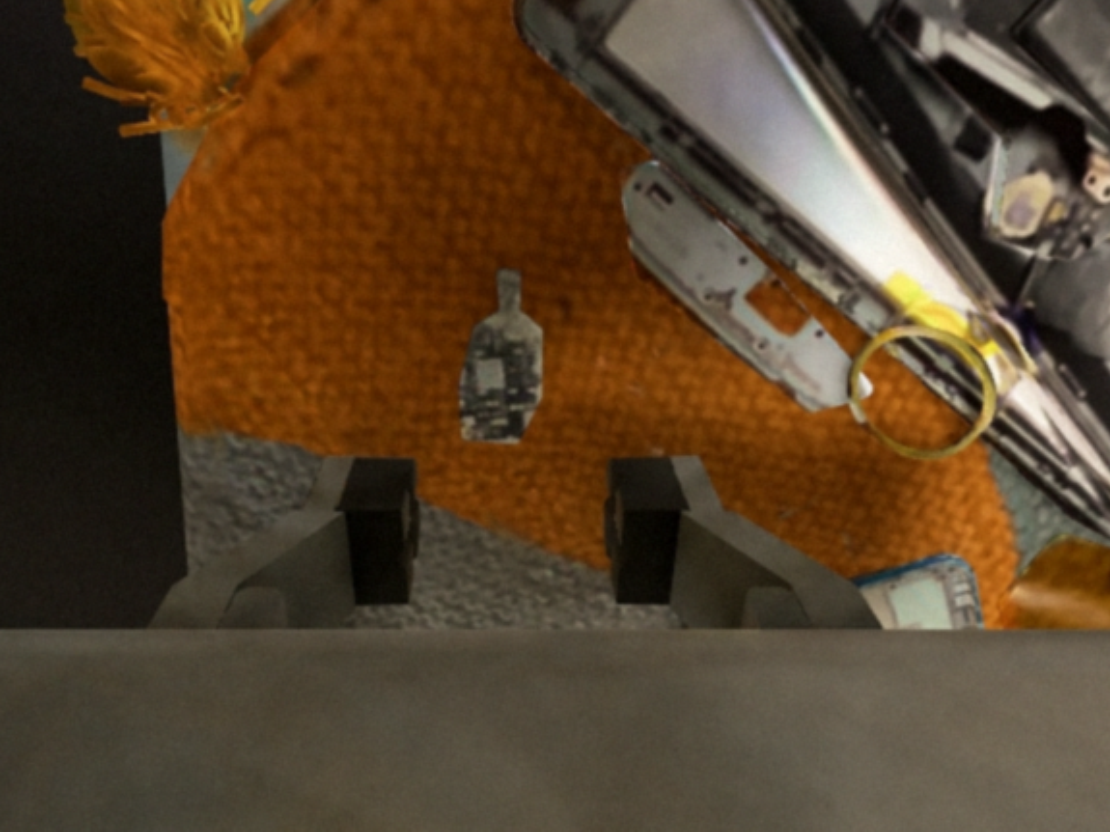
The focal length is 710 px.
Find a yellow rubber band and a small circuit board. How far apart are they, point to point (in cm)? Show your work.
Yellow rubber band: at (979, 363), depth ~ 13.2 cm
Small circuit board: at (491, 414), depth ~ 14.6 cm
Difference across the image ~ 9.1 cm
Depth difference = 14.6 - 13.2 = 1.4 cm
Distance = sqrt(difference across the image**2 + depth difference**2) = sqrt(9.1**2 + 1.4**2) = 9.2 cm
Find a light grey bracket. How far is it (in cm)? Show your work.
Location: (721, 298)
Edges: (696, 325), (760, 259)
Size in the image = sqrt((760 - 696)**2 + (325 - 259)**2) = 92 px
True size ~ 1.7 cm
Distance from the camera = focal length * true size / size in the image = 710 * 1.7 / 92 = 13.1 cm
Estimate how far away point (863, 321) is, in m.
0.134
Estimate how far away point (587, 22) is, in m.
0.114
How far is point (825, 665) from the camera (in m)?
0.065
